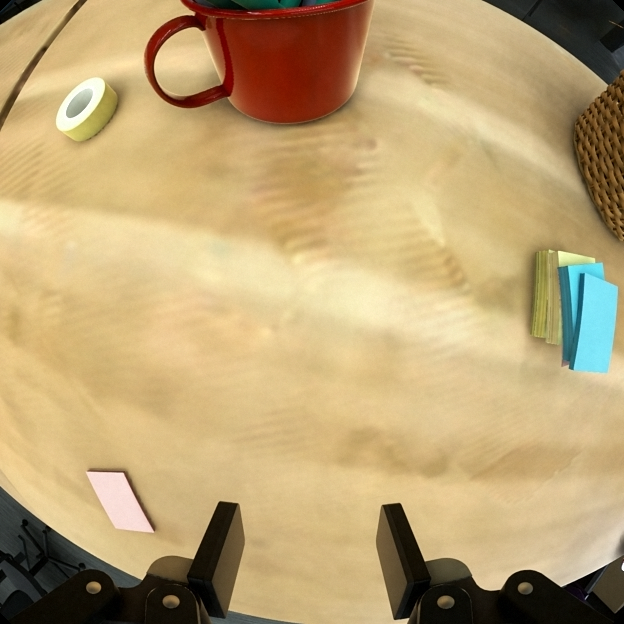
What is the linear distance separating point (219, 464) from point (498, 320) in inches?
7.00

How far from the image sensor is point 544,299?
136 mm

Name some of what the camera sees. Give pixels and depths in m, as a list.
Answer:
- red mug (278, 79): 0.101 m
- wicker basket (604, 148): 0.109 m

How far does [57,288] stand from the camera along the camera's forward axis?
0.471 ft

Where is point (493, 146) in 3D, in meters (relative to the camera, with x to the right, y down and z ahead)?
(0.114, -0.104, 0.144)

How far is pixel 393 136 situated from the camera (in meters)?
0.143

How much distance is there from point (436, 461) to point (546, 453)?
97mm

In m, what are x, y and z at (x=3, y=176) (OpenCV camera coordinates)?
(-0.269, -0.118, 0.139)

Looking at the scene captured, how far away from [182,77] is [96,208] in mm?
102

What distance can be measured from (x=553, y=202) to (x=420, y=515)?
0.733ft

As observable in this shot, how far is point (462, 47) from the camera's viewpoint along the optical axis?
14.1 centimetres

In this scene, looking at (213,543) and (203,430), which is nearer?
(213,543)

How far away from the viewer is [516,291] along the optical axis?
147mm

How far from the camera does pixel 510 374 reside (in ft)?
0.486

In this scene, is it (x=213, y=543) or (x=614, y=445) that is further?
(x=614, y=445)

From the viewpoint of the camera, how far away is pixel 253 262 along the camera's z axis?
0.145 meters

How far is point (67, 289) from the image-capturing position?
144 mm
